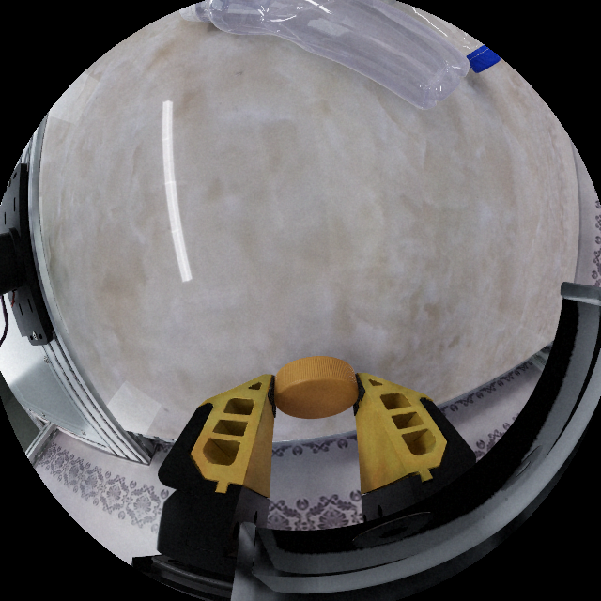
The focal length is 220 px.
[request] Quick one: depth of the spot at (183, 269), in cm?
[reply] 11.4 cm.
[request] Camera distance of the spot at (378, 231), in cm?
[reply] It's about 11.5 cm away.
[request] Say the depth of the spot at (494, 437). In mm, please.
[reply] Estimated at 169 mm.
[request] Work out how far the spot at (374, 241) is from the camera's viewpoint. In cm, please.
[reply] Its depth is about 11.7 cm.
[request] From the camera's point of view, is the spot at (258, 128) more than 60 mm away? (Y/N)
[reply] Y
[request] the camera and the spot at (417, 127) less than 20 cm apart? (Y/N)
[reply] Y
